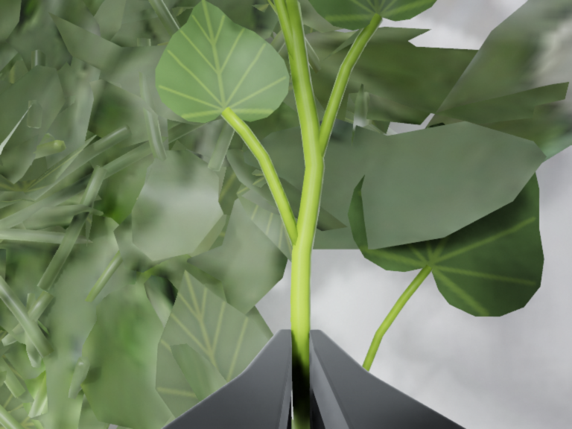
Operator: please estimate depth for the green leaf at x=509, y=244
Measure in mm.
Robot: 164 mm
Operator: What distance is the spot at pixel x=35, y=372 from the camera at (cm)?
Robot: 22 cm
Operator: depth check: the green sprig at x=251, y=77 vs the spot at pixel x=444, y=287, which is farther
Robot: The spot at pixel x=444, y=287
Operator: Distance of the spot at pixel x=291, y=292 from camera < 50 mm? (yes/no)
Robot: No
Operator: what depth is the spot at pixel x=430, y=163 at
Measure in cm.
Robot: 15 cm
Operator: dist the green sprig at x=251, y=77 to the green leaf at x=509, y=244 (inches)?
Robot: 4 in
